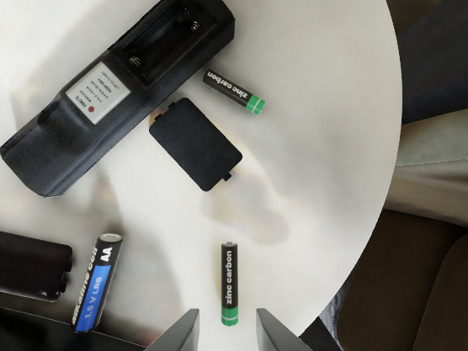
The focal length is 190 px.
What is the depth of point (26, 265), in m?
0.109
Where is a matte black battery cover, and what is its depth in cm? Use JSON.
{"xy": [172, 134], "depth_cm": 12.3}
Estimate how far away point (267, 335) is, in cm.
6.0
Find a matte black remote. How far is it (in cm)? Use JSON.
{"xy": [70, 146], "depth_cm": 10.7}
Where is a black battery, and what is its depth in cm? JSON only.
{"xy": [230, 269], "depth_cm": 10.8}
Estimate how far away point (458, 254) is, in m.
0.413
